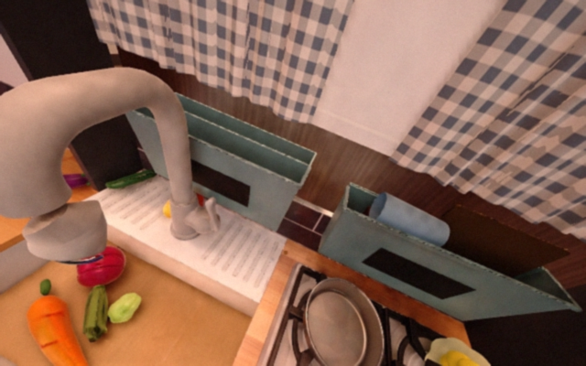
The point at (528, 92) sits 13.2 centimetres from the camera.
Along the depth axis, the point at (342, 286) lies beyond the tap spout seen at (68, 110) by 15.8 centimetres.
The distance between the lens and the tap lever seen at (200, 220) is 26.0 centimetres.
Between the light green vegetable seen at (122, 315) and the light blue cylinder seen at (400, 212), the more distant from the lens is the light green vegetable.
In camera coordinates, the orange carrot seen at (64, 342) has a depth of 22.0 centimetres.
The distance from the camera to the green cucumber seen at (141, 177) is 33.4 centimetres.
Straight-line distance, the orange carrot seen at (64, 342) to the light green vegetable seen at (122, 315): 5.2 centimetres.
